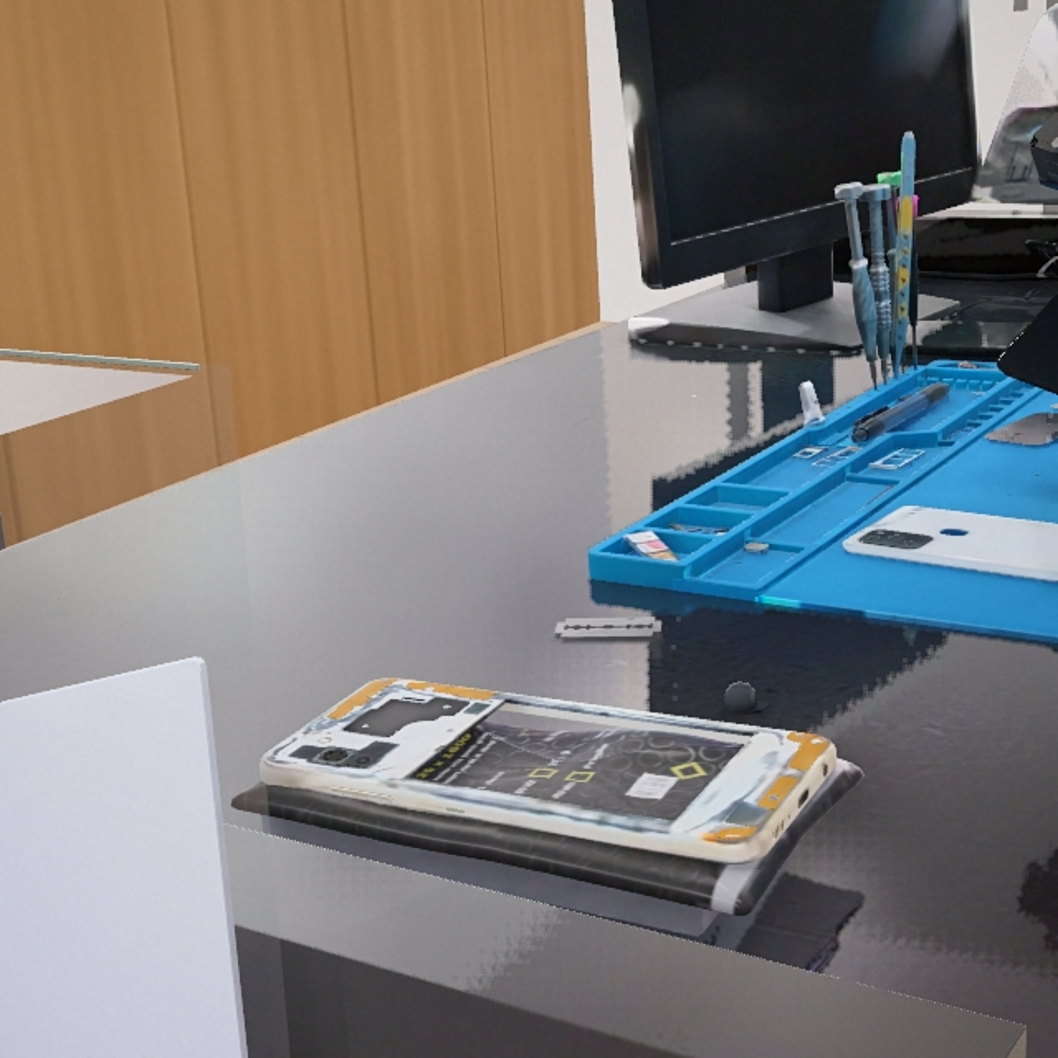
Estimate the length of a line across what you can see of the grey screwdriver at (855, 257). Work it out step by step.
Actual size ≈ 10.4 cm
Edges: (847, 183), (867, 362)
Size in pixels = √((867 - 847)² + (362 - 183)²) = 180 px
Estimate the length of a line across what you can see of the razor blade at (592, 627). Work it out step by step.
Actual size ≈ 4.3 cm
Edges: (555, 628), (661, 626)
Size in pixels = √((661 - 555)² + (628 - 626)²) = 106 px
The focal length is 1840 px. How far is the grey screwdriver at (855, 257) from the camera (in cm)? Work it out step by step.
Depth = focal length × actual size / size in pixels = 1840 × 10.4 / 180 = 106.3 cm
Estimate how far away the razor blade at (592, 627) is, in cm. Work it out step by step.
Depth = focal length × actual size / size in pixels = 1840 × 4.3 / 106 = 74.6 cm
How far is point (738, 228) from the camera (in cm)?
121.8
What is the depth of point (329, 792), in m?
0.546
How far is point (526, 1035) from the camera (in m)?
0.386
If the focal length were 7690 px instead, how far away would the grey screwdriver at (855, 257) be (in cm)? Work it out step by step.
Depth = focal length × actual size / size in pixels = 7690 × 10.4 / 180 = 444.3 cm
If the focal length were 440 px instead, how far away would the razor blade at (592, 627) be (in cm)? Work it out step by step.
Depth = focal length × actual size / size in pixels = 440 × 4.3 / 106 = 17.8 cm
